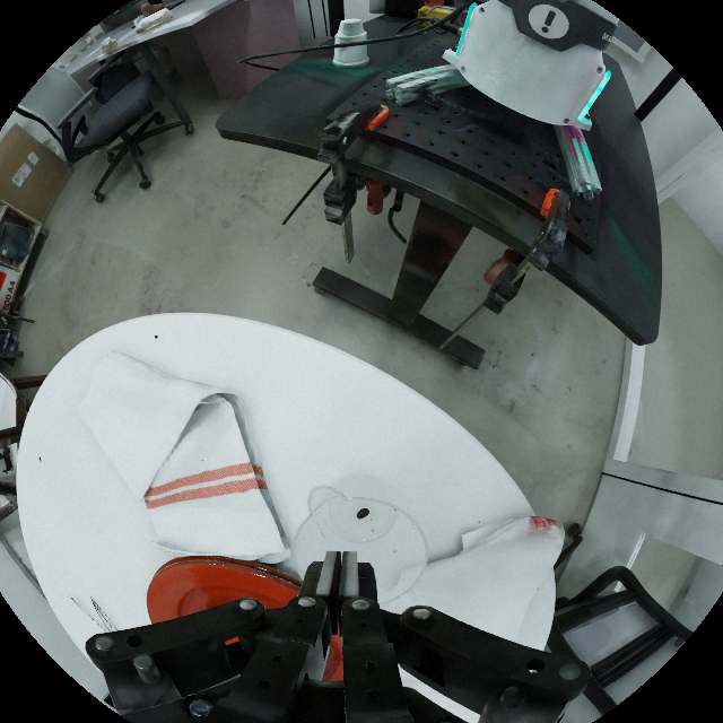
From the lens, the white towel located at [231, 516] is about 21.7 cm away.
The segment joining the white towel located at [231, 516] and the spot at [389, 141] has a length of 38.2 cm.
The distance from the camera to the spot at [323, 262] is 103.6 cm.
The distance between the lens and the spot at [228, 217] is 106.3 cm.
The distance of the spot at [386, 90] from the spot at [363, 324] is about 80.0 cm.
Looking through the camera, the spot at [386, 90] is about 22.8 cm away.
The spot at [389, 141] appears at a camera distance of 23.6 cm.
